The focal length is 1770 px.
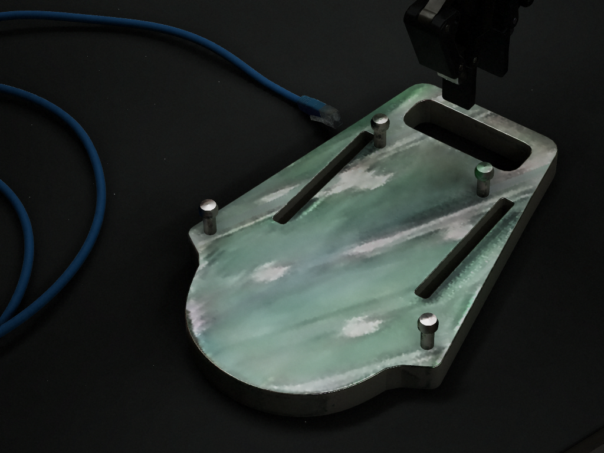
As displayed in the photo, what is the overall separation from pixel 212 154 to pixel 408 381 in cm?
24.1

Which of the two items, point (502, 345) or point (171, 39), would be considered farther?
point (171, 39)

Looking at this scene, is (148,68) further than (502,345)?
Yes

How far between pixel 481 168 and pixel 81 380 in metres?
0.281

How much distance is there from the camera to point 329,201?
44.25 inches

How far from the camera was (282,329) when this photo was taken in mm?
1050

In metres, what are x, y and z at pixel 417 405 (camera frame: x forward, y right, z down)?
(1.035, 0.068, 0.105)

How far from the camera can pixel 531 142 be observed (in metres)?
1.157

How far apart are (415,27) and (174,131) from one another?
8.75 inches

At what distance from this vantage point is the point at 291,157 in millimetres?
1187

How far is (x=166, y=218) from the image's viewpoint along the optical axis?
1.151 m

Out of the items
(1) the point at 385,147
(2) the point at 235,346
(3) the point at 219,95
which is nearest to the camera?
(2) the point at 235,346

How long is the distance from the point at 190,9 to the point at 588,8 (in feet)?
0.956

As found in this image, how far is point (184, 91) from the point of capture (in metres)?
1.239

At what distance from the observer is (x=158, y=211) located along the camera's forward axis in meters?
1.156

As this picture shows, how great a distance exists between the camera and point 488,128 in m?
1.171

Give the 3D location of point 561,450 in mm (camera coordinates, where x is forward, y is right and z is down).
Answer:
(1008, 148, 128)
